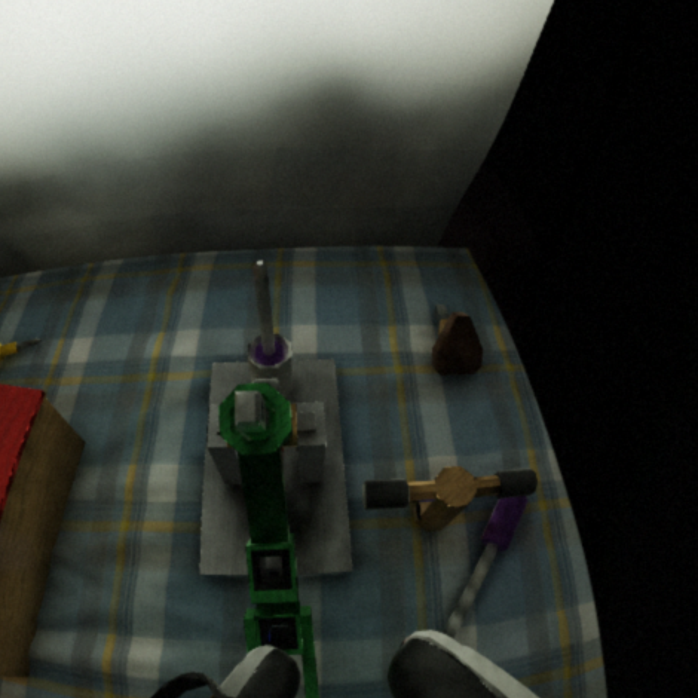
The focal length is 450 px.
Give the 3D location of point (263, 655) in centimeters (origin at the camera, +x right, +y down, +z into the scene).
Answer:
(-2.5, 9.3, 11.3)

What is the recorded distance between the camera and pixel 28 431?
197 mm

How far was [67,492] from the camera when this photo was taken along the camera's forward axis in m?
0.24

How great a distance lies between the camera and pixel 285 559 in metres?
0.17

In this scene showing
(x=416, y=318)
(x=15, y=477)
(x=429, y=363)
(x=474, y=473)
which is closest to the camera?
(x=15, y=477)

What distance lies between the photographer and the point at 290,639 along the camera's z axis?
0.539 ft

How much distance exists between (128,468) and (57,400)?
0.285ft

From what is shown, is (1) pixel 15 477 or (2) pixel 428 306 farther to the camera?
(2) pixel 428 306

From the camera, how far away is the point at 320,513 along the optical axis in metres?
0.24

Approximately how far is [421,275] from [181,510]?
26.7cm

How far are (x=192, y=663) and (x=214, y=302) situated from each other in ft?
0.86

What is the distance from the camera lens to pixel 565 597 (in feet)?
0.75

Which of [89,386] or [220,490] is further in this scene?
[89,386]

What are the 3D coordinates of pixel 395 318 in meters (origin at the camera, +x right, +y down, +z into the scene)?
(0.037, -0.024, 0.351)

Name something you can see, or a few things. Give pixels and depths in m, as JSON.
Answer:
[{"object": "handlebar", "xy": [437, 496], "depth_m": 0.214}, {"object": "seat", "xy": [456, 349], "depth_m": 0.308}, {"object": "purple-handled rod", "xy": [508, 520], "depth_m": 0.241}]

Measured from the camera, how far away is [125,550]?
22.7cm

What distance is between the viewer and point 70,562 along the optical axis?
21.5 cm

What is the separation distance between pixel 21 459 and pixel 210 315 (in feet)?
0.60
